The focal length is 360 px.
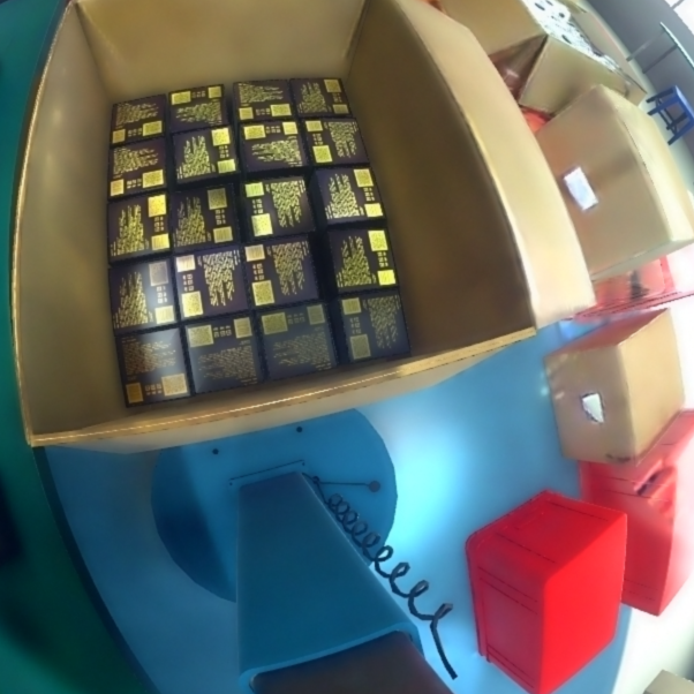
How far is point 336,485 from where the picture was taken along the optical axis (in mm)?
775

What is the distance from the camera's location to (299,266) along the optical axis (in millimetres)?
468

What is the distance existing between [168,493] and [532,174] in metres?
0.849

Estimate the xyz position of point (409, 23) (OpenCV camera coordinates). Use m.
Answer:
(0.081, -0.372, 0.301)

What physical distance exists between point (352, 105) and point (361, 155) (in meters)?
0.128

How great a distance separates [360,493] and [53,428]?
681mm

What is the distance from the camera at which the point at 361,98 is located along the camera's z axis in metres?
0.494

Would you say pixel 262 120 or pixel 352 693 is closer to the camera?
pixel 352 693

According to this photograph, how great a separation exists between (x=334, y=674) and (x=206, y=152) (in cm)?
60.2

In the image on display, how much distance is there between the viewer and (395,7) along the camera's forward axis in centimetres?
30.8

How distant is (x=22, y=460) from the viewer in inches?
9.22

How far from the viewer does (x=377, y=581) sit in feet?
0.961

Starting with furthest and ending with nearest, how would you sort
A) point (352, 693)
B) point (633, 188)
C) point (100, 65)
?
point (633, 188) → point (100, 65) → point (352, 693)

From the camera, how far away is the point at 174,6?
0.922 feet

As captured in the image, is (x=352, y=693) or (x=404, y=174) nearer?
(x=352, y=693)

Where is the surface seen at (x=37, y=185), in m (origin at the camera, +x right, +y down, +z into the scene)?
(-0.270, -0.137, 0.213)

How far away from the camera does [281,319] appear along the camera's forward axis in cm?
45.8
